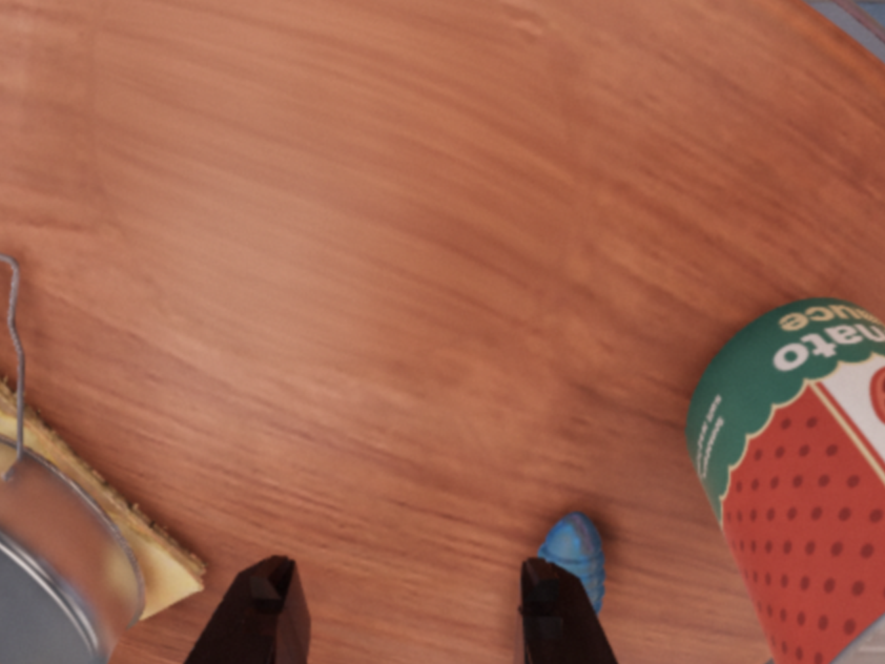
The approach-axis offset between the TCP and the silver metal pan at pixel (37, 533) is 0.6 inches.
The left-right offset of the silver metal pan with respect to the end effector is 4.0 inches to the left.
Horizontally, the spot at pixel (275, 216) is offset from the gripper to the left.
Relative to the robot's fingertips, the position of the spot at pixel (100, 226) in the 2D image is higher.
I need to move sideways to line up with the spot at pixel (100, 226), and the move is 2.9 inches to the left.
